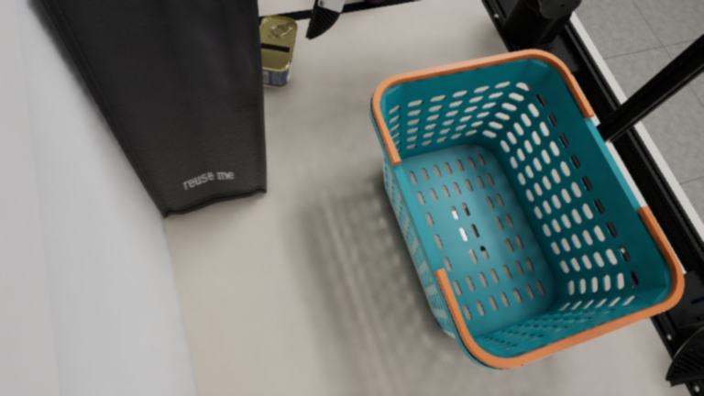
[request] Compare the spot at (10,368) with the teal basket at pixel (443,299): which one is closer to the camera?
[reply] The spot at (10,368).
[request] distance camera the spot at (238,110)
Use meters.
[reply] 0.467 m.
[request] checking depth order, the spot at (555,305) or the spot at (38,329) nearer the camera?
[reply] The spot at (38,329).
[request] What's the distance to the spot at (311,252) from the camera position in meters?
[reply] 0.644 m.
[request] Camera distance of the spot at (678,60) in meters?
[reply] 0.639 m.
